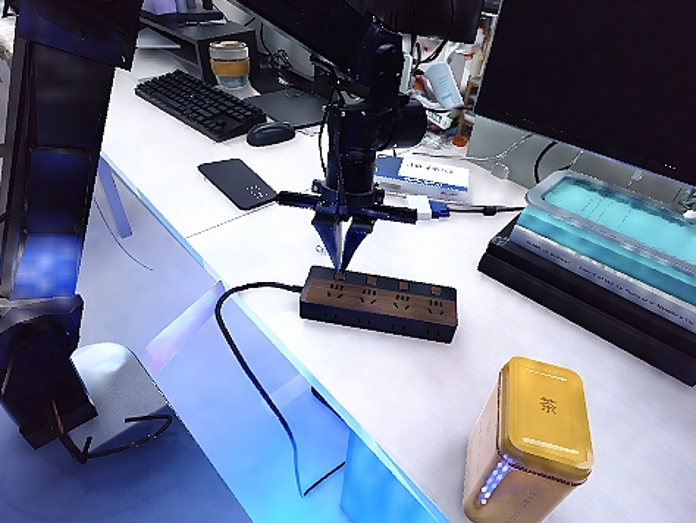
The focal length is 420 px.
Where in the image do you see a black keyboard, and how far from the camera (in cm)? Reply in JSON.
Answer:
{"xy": [178, 87], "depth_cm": 102.1}

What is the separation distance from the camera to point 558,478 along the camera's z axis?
0.28 meters

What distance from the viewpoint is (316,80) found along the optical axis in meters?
1.08

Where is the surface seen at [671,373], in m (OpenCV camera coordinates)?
(0.380, 0.131, 0.488)

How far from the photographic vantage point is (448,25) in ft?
3.01

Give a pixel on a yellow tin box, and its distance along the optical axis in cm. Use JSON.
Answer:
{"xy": [492, 489], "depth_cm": 32.0}

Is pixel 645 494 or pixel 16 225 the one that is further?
pixel 645 494

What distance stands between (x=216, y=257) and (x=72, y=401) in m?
0.26

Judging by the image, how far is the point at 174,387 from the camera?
1.28 meters

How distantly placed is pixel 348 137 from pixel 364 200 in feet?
0.24

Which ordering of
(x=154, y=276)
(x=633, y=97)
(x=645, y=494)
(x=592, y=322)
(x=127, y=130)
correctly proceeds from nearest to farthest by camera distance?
(x=645, y=494)
(x=633, y=97)
(x=592, y=322)
(x=127, y=130)
(x=154, y=276)

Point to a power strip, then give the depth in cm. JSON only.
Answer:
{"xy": [398, 309], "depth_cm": 50.6}

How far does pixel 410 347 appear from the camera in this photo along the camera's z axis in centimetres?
50.4

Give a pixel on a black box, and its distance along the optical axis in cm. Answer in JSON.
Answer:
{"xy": [621, 337], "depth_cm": 50.9}

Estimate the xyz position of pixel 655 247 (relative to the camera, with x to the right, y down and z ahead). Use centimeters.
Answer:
(39.0, -1.8, 52.5)

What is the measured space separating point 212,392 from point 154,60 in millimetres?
975

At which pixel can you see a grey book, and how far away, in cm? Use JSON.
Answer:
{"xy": [680, 313], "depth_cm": 48.4}

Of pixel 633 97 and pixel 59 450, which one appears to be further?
pixel 633 97

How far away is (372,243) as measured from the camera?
65.3 cm

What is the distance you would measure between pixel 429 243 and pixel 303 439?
0.78 m

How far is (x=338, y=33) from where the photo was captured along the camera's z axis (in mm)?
370

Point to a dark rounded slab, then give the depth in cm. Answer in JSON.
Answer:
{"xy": [244, 197], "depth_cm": 71.5}

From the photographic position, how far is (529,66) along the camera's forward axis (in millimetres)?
538
